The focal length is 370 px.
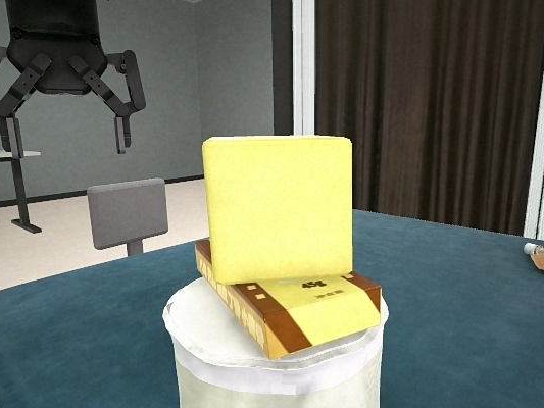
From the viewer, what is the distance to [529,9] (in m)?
0.792

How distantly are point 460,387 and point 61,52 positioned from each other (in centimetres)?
45.1

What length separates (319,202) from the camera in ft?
0.599

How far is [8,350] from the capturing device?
0.349 metres

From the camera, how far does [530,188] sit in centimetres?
83.8

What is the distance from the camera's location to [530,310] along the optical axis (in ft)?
1.285

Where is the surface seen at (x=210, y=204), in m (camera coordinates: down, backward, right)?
(0.000, -0.177, -0.029)

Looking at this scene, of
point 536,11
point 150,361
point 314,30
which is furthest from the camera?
point 314,30

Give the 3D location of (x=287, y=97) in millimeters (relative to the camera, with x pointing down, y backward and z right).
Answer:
(-333, -1168, 49)

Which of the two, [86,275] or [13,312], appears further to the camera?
[86,275]

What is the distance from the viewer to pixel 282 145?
17.6cm

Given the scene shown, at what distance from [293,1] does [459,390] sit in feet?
3.599

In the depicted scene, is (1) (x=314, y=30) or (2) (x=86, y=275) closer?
(2) (x=86, y=275)

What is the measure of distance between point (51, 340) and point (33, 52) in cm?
27.0

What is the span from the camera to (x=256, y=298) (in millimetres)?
170

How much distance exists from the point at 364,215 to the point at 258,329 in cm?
69.7

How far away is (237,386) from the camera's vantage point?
0.572 feet
